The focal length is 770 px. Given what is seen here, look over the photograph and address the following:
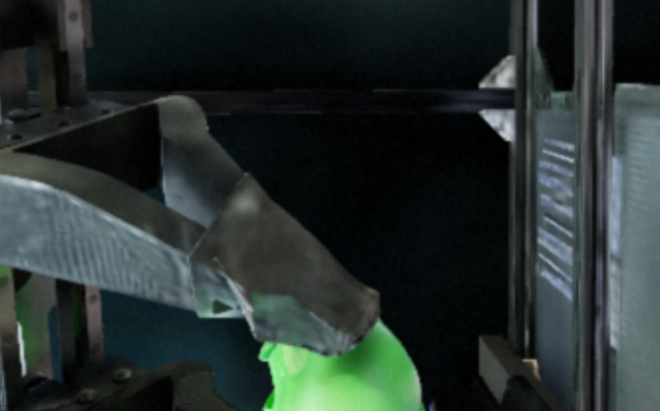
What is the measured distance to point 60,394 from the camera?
20.1 cm

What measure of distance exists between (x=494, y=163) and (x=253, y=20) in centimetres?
27.5

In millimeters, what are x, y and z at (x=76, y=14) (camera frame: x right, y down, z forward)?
(-61, -46, 177)

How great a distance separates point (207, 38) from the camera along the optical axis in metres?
0.726

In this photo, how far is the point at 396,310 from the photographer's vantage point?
30.79 inches

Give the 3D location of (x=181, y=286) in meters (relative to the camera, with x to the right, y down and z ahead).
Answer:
(-0.027, 0.014, 0.143)

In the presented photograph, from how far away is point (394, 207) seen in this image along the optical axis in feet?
2.457

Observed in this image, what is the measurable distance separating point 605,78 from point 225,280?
443 millimetres

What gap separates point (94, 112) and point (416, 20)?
59.0 centimetres

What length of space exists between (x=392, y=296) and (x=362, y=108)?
0.199 metres

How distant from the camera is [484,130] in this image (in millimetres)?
739

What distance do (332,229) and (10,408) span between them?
549 millimetres

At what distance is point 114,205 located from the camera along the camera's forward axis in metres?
0.143

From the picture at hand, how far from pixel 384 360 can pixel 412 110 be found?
0.559 metres

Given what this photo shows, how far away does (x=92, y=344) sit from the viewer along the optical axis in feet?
0.690

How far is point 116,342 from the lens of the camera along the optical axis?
785 mm

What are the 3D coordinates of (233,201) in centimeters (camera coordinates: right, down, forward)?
(-2.0, -0.1, 15.6)

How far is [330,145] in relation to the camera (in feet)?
2.372
